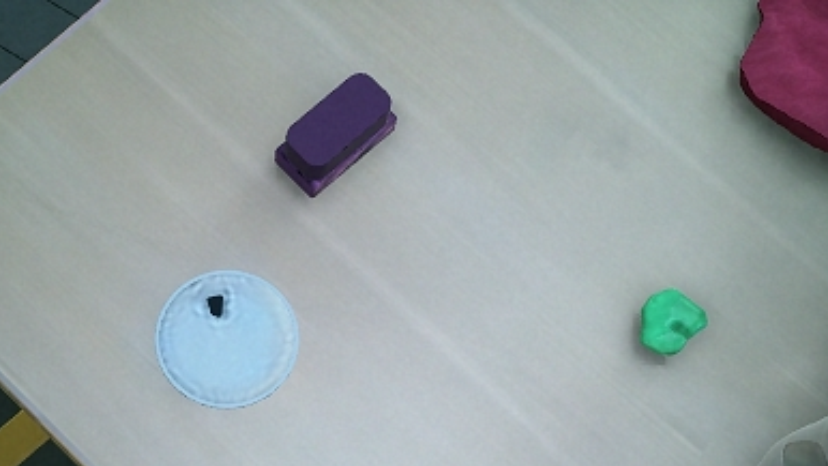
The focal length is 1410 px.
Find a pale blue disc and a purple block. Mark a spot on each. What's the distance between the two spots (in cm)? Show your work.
Pale blue disc: pixel (228, 338), depth ≈ 74.6 cm
Purple block: pixel (342, 125), depth ≈ 75.4 cm
Difference in the image plane ≈ 12.9 cm
Depth difference = 75.4 - 74.6 = 0.8 cm
Total distance = sqrt(difference in the image plane^2 + depth difference^2) = sqrt(12.9^2 + 0.8^2) = 12.9 cm
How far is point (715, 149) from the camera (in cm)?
80.1
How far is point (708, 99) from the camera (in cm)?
81.0
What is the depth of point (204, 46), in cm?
80.0
